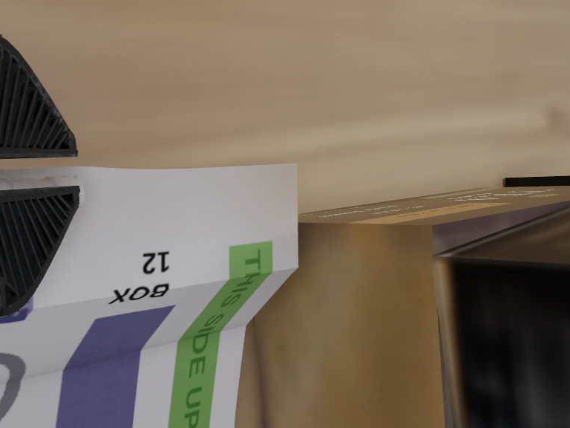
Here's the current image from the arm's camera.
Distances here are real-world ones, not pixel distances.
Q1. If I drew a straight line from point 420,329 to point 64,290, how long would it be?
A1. about 0.108 metres

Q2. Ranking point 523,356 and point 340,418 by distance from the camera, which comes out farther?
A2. point 340,418

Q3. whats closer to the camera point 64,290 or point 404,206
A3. point 64,290

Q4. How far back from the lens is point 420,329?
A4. about 0.248 metres

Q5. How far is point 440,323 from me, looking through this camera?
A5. about 0.242 metres

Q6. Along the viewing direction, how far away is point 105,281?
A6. about 0.220 metres

